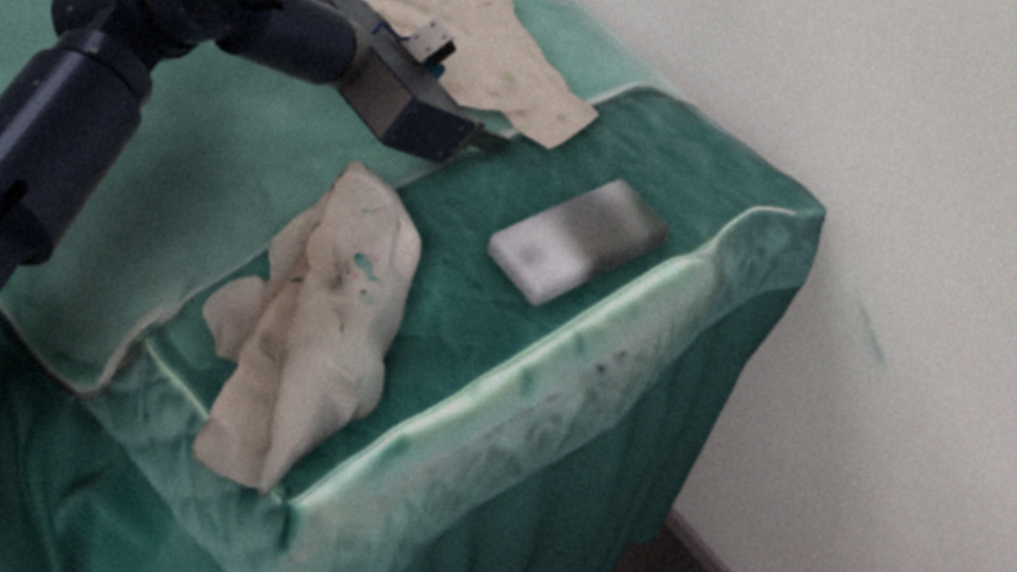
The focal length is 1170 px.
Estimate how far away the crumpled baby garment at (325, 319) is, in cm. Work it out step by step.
True size: about 22.6 cm
Endpoints: (192, 446), (418, 232)
Size in the image = sqrt((418 - 192)^2 + (446 - 232)^2) = 311 px
Depth = focal length * true size / size in the image = 1170 * 22.6 / 311 = 85.0 cm
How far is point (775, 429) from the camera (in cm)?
134.9
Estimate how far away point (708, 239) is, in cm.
105.1
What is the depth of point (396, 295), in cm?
86.7
